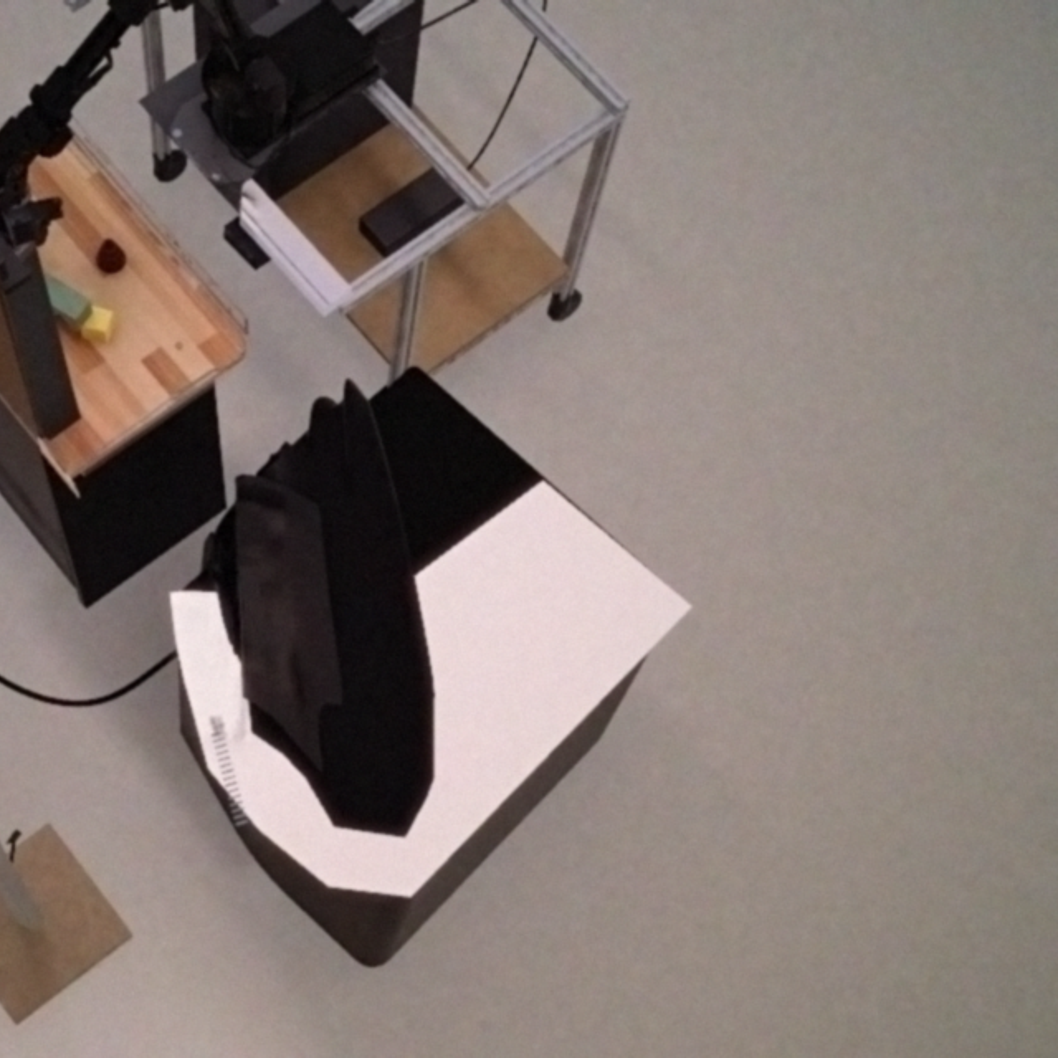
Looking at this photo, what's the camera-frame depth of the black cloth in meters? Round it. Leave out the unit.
2.1
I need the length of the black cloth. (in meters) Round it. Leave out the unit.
0.4
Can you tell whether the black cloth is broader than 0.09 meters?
Yes
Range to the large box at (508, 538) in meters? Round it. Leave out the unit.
2.2
